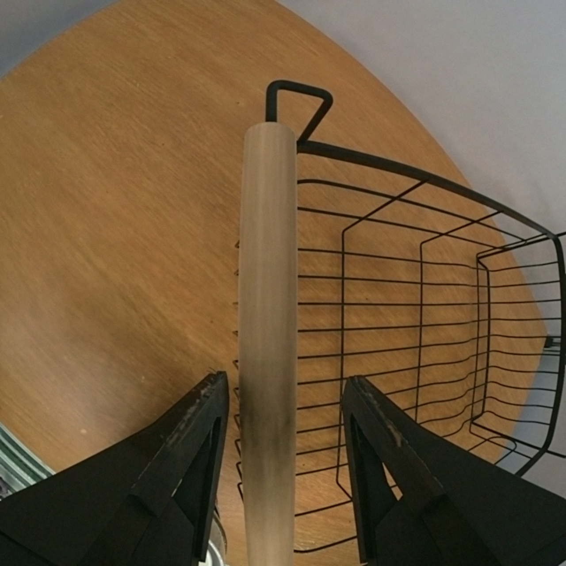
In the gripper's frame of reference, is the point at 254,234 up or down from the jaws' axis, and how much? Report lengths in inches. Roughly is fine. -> up by 2 in
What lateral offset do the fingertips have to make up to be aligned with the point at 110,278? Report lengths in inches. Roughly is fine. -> left by 7 in
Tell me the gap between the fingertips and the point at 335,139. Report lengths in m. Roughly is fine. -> 0.34 m
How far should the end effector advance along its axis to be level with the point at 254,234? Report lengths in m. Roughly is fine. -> 0.02 m
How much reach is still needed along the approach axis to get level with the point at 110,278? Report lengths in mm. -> 156 mm
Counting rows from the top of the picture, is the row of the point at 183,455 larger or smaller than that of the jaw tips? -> larger
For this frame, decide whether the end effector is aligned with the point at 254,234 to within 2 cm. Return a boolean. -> false
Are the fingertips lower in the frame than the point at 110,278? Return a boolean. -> true
